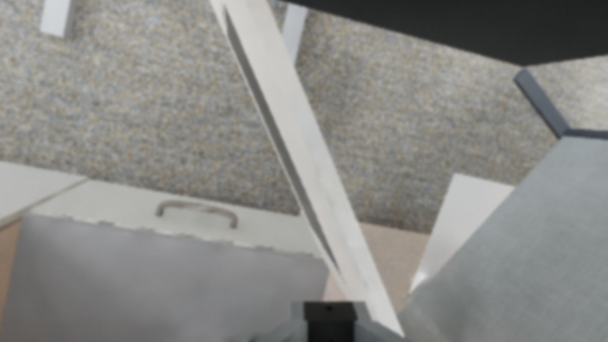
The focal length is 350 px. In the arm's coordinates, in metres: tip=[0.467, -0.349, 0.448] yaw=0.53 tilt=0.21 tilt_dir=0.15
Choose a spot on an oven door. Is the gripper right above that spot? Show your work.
Oven door: at (328, 198)
Spot straight below the gripper: (257, 158)
Gap right in the image ≈ 0.004 m
Gap up in the image ≈ 0.044 m, ignoring height (the point only appears below the landing spot because of the viewpoint)
Image right, in the arm's axes = (cos(yaw), sin(yaw)) = (cos(0.53), sin(0.53)) = (0.863, 0.506)
Image up, in the arm's axes = (-sin(yaw), cos(yaw)) = (-0.506, 0.863)
Move = gap right × image right + gap up × image up = 0.004 × (0.863, 0.506) + 0.044 × (-0.506, 0.863) = (-0.019, 0.040) m
Goal = tip + move = (0.467, -0.349) + (-0.019, 0.040) = (0.448, -0.309) m
Length of the move = √((-0.019)² + 0.040²) = 0.044 m
Lined up (within 0.02 m)? 0.044 ≥ 0.02, so no
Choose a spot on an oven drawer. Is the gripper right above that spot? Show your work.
Oven drawer: at (297, 241)
Spot straight below the gripper: (257, 158)
Gap right in the image ≈ 0.038 m
Gap up in the image ≈ -0.082 m
Image right, in the arm's axes = (cos(yaw), sin(yaw)) = (cos(0.53), sin(0.53)) = (0.863, 0.506)
Image up, in the arm's axes = (-sin(yaw), cos(yaw)) = (-0.506, 0.863)
Move = gap right × image right + gap up × image up = 0.038 × (0.863, 0.506) + (-0.082) × (-0.506, 0.863) = (0.074, -0.052) m
Goal = tip + move = (0.467, -0.349) + (0.074, -0.052) = (0.541, -0.401) m
Length of the move = √(0.074² + (-0.052)²) = 0.090 m
Lined up (within 0.02 m)? 0.090 ≥ 0.02, so no
